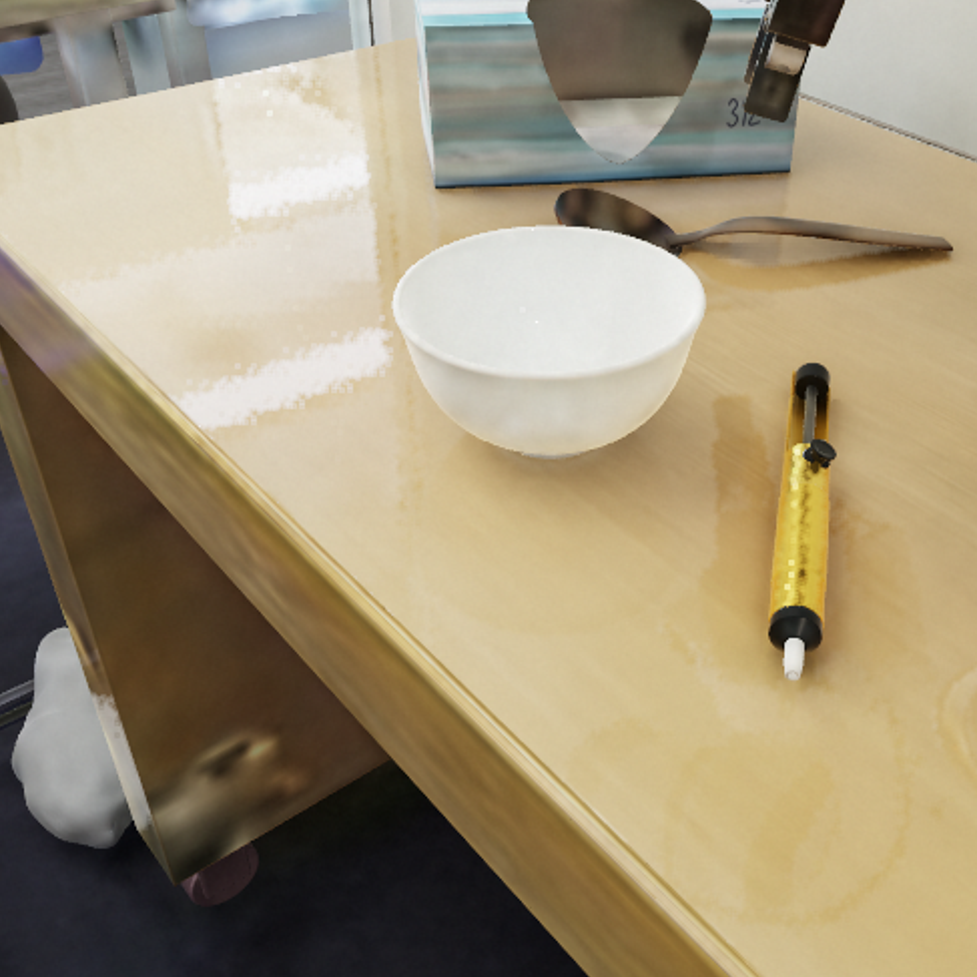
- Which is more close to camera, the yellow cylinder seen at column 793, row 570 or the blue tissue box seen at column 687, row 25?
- the yellow cylinder
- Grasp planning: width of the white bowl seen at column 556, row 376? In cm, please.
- 10.8 centimeters
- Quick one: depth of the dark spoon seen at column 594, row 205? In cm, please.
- 65.4 centimeters
